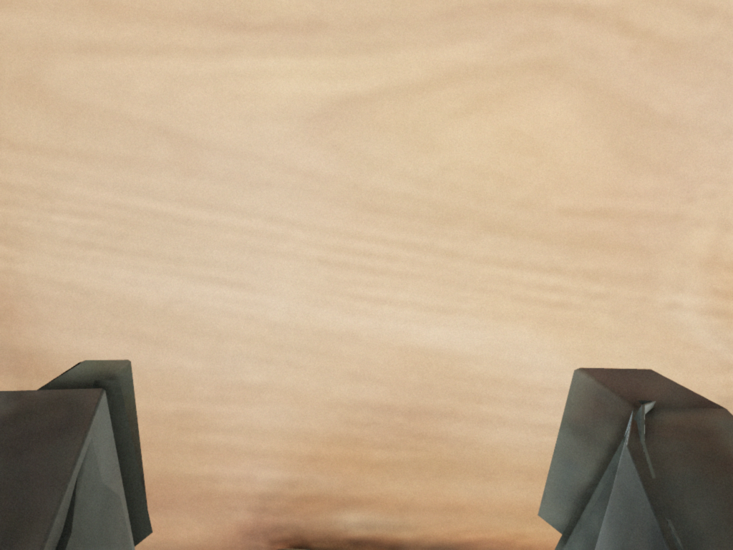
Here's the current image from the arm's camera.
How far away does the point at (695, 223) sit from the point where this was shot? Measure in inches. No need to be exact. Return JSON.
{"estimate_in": 9}
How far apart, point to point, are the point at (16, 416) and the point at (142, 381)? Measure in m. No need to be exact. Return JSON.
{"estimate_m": 0.22}
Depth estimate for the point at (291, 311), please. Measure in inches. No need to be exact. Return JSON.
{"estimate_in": 10}
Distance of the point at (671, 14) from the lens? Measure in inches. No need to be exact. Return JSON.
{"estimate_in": 8}
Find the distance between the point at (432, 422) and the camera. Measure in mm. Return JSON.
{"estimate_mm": 284}
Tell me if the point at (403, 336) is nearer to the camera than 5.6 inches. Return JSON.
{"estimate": false}
